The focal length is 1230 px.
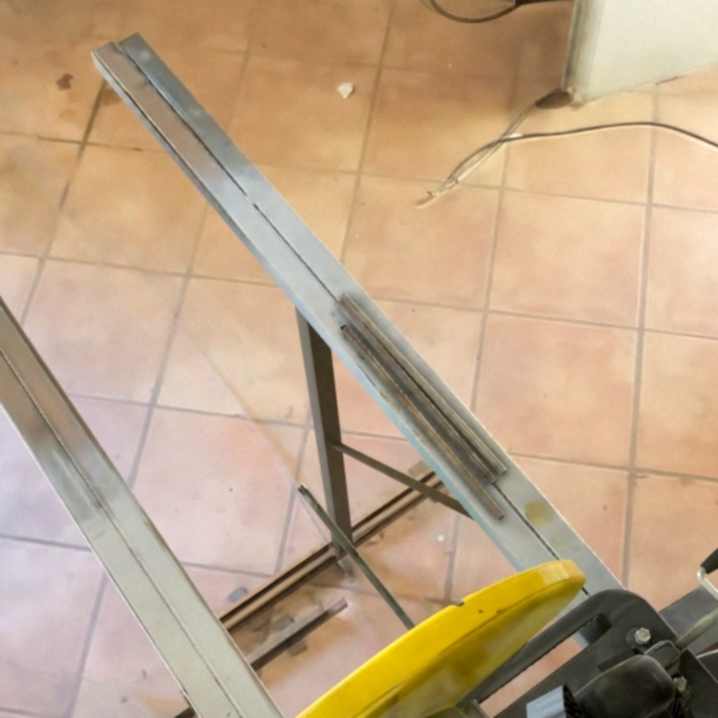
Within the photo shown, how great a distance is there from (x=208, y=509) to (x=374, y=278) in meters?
0.591

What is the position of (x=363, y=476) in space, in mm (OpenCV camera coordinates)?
(8, 220, 2300)

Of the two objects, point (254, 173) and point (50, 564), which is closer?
point (254, 173)

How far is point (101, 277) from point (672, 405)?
1173 mm

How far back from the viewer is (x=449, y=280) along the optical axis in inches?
98.63

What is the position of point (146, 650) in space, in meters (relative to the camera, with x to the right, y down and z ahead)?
(-0.372, 0.510, 2.152)

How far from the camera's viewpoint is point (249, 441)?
2.342m

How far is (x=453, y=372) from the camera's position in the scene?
2.401 m

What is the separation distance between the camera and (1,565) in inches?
88.01

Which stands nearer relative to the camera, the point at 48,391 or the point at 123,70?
the point at 48,391

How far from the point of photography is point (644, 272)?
8.204ft

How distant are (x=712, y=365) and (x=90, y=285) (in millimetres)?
1258

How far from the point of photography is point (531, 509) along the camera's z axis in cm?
125.8

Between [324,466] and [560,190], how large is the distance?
101.1 cm

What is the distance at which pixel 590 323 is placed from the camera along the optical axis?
96.29 inches

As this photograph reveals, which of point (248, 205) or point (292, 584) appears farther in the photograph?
point (292, 584)

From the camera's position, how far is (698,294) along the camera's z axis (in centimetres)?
247.2
